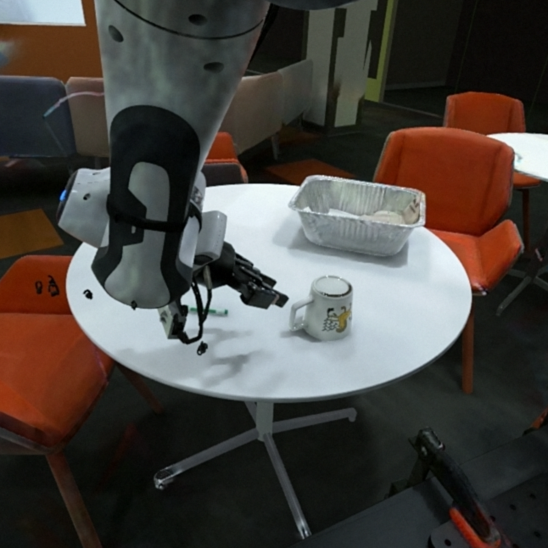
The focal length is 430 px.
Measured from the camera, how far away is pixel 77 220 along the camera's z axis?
495mm

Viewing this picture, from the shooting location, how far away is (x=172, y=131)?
286mm

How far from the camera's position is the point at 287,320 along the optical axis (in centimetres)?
81.9

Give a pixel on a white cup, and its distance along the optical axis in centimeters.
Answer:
(329,320), 75.2 centimeters

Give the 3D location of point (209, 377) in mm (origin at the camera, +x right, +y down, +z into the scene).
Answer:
(-101, 165, 688)

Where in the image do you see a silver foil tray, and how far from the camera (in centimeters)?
[366,200], 119.0 centimeters

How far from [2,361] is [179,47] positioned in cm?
108.9

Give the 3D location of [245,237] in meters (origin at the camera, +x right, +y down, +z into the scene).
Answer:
(-0.072, -0.094, 1.100)

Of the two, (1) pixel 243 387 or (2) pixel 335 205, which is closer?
(1) pixel 243 387

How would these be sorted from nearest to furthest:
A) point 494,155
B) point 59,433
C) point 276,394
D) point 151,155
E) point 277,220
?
point 151,155 → point 276,394 → point 59,433 → point 277,220 → point 494,155

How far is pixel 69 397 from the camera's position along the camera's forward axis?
1.01 m

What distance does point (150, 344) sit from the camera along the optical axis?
748mm

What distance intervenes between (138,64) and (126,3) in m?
0.03

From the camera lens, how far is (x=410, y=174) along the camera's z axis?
189.0cm

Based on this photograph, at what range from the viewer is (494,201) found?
5.768 ft

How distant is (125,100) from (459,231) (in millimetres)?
1831

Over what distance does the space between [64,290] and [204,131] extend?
1119 mm

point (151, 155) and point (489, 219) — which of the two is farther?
point (489, 219)

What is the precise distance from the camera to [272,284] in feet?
2.42
